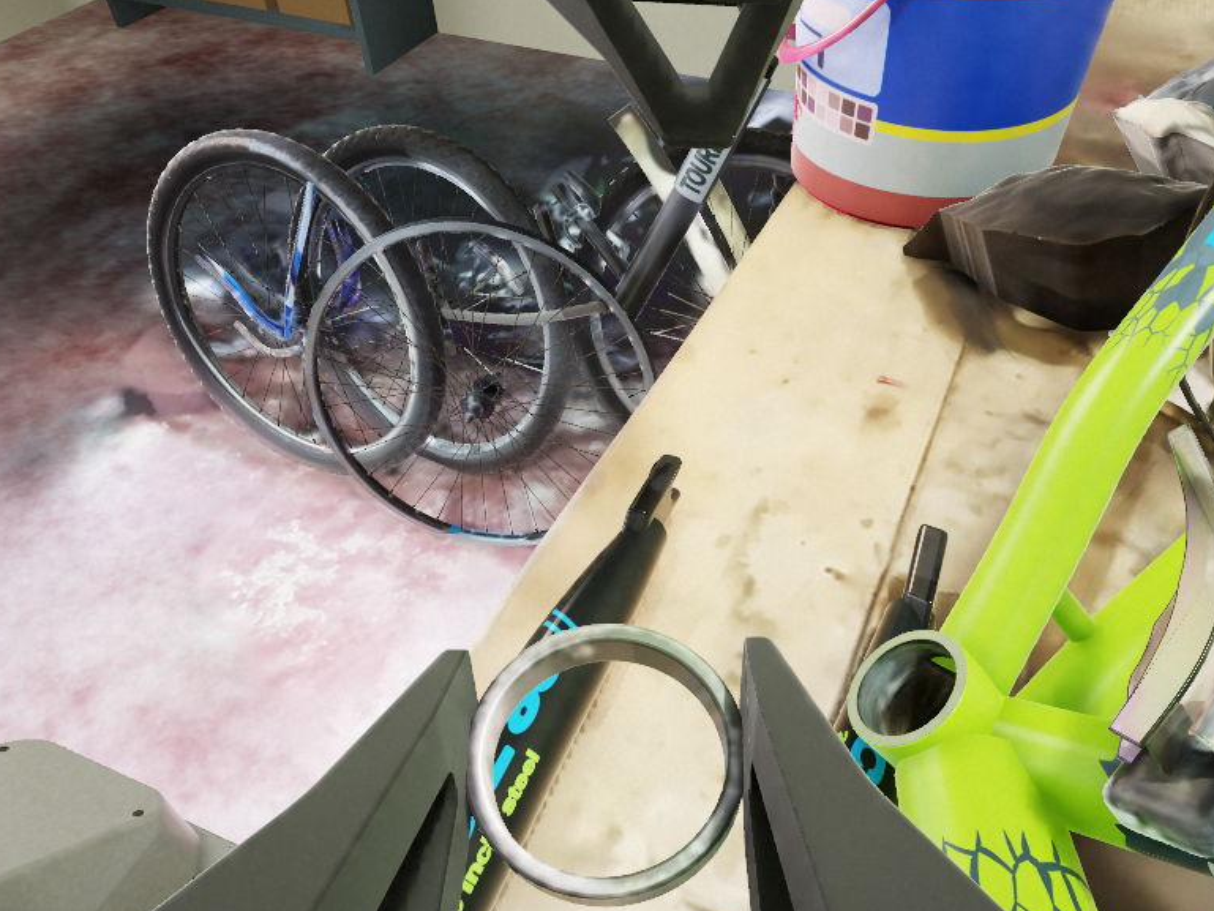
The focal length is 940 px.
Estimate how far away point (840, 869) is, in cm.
6.9
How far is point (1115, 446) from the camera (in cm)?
28.8
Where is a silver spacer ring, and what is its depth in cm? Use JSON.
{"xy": [717, 828], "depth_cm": 11.0}
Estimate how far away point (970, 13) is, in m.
0.49
